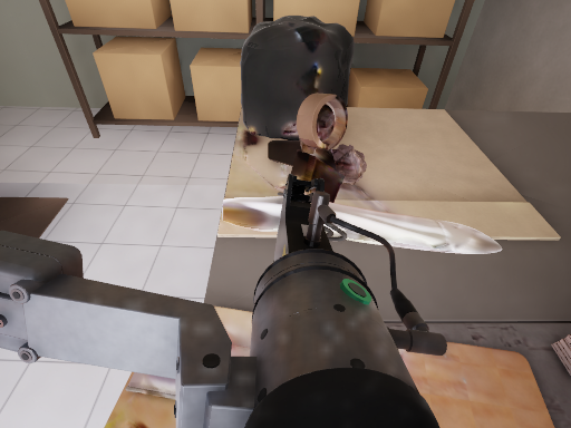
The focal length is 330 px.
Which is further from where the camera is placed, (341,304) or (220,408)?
(341,304)

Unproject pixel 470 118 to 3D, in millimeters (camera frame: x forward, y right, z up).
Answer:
(991, 560, 289)

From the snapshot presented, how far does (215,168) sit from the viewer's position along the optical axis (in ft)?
7.293

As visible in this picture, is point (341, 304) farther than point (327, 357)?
Yes

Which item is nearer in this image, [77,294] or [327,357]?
[327,357]

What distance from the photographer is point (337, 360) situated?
0.299 feet

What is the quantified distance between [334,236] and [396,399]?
191mm

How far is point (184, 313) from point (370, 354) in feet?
0.224

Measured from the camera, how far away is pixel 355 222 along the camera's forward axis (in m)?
0.275

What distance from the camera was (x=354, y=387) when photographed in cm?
8.1

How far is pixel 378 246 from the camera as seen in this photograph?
0.580 metres

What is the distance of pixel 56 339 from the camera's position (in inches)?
4.96

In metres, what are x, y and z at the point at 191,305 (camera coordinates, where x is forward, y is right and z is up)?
(0.127, -0.037, -0.036)

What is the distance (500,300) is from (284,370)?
21.08 inches

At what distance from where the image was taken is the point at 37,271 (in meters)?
0.124

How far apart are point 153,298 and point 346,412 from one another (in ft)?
0.278

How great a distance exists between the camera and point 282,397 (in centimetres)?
8.4
